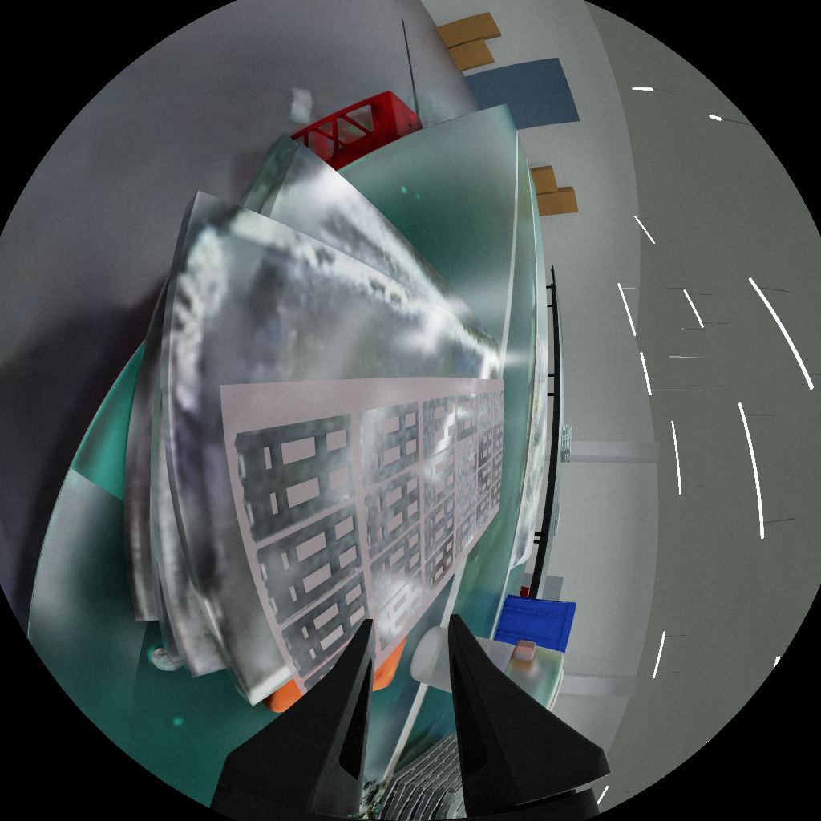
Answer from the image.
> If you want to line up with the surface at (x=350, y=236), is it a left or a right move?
left
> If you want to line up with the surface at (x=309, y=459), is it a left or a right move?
left
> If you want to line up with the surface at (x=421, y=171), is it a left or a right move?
right
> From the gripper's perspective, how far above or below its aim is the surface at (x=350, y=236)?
0.159 m up
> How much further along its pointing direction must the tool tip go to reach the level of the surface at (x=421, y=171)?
roughly 0.306 m
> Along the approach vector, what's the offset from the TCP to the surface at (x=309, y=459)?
roughly 0.029 m
